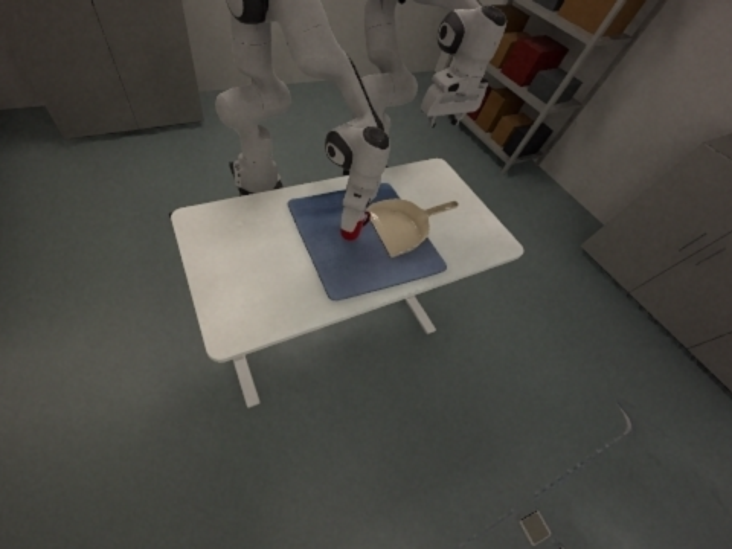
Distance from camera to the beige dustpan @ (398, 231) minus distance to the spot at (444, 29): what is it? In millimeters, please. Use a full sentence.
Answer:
Seen from the camera, the beige dustpan @ (398, 231) lies further off than the spot at (444, 29) by about 277 mm.
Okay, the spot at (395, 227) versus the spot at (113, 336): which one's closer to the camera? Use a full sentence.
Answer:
When the spot at (395, 227) and the spot at (113, 336) are compared by distance to the camera, the closer is the spot at (395, 227).
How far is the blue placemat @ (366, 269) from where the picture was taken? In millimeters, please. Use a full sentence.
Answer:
In camera coordinates, the blue placemat @ (366, 269) has a depth of 1075 mm.
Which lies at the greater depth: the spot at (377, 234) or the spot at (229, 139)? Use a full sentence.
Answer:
Checking the spot at (377, 234) against the spot at (229, 139), the farther from the camera turns out to be the spot at (229, 139).
